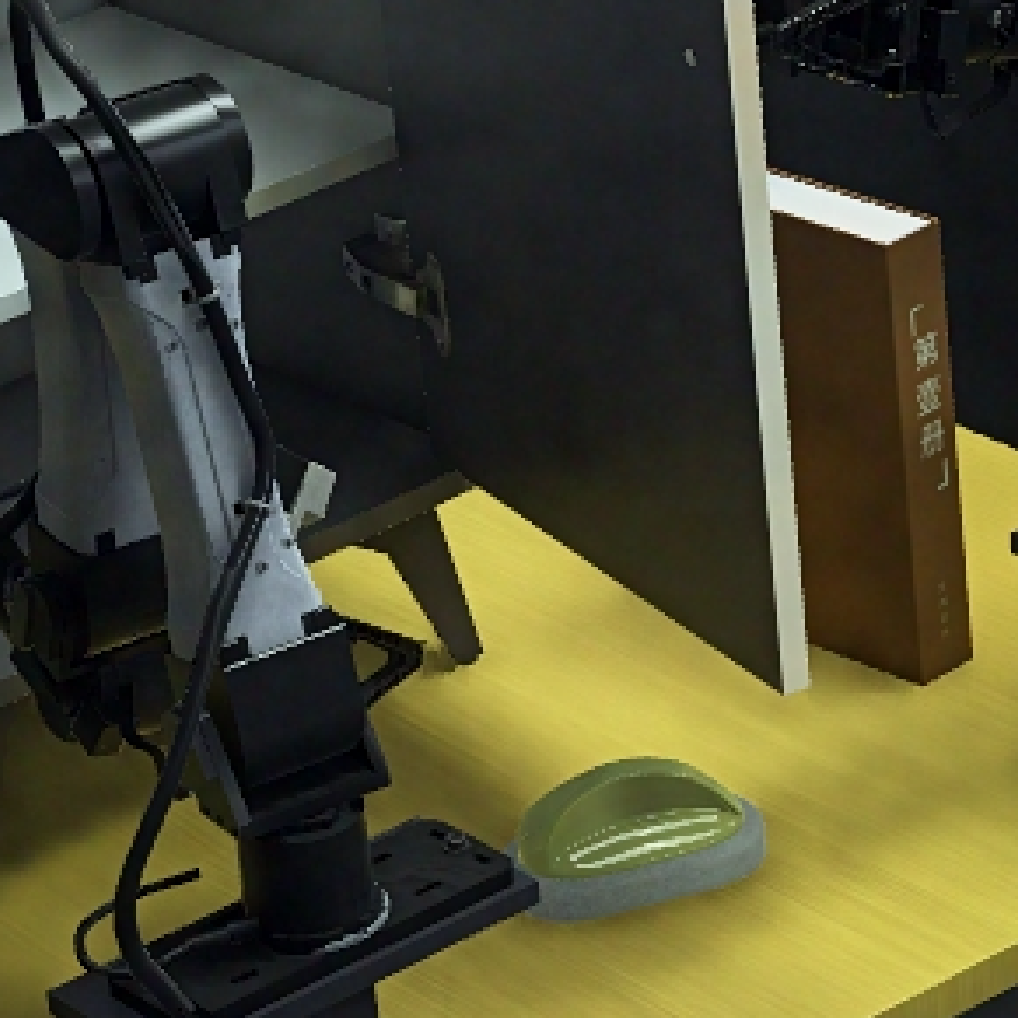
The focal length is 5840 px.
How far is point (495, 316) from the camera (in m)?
3.113
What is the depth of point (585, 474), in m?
3.073
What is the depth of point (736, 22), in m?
2.783
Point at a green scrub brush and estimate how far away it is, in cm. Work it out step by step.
Pixel: (676, 827)
Opposite edges: (615, 763), (650, 902)
Apparent size = sqrt((650 - 615)**2 + (902 - 763)**2) = 143 px
True size ~ 7.5 cm
Depth = focal length * true size / apparent size = 5840 * 7.5 / 143 = 306.3 cm
